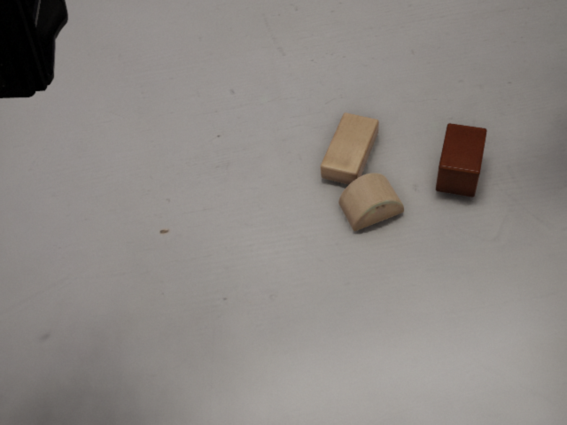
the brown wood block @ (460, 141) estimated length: 2 inches
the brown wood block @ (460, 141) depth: 20 inches
